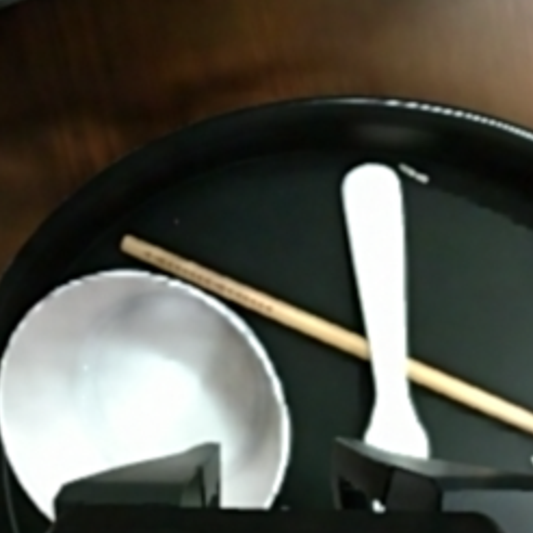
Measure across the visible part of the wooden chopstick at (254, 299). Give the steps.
Real size ≈ 11.7 cm
Endpoints: (123, 241), (370, 351)
Apparent size = sqrt((370 - 123)^2 + (351 - 241)^2) = 270 px
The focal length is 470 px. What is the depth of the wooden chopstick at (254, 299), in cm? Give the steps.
Depth = focal length * real size / apparent size = 470 * 11.7 / 270 = 20.4 cm
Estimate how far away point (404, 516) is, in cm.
7.1
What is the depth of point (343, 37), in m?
0.187
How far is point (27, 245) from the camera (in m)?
0.203
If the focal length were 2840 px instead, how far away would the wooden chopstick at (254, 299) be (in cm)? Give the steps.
Depth = focal length * real size / apparent size = 2840 * 11.7 / 270 = 123.1 cm
